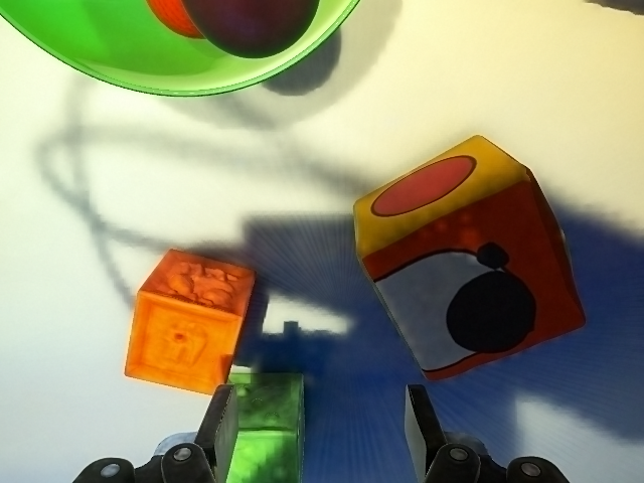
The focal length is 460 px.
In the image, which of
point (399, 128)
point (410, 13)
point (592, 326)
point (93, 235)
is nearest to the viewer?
point (410, 13)

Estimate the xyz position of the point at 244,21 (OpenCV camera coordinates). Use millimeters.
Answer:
(-26, -73, 153)

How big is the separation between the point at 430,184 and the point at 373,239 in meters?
0.043

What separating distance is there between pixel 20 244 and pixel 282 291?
0.157 metres

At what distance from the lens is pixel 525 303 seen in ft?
0.646

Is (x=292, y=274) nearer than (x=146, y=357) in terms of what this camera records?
No

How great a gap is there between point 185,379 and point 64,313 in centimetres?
10.4

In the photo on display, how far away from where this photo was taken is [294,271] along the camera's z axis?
28.3 centimetres

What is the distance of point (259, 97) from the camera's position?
24.4 centimetres

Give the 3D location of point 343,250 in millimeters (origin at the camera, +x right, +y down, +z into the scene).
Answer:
(13, 5, 278)

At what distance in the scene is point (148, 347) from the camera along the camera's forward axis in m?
0.242

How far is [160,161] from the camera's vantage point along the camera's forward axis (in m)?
0.257

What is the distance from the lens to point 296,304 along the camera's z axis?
29.2 centimetres

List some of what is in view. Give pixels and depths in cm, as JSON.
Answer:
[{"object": "orange-red cube", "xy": [210, 298], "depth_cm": 24.2}]

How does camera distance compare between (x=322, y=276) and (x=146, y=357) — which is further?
(x=322, y=276)

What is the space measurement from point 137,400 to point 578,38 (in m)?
0.344

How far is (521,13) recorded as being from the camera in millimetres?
229

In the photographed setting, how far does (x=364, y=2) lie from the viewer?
22.7cm
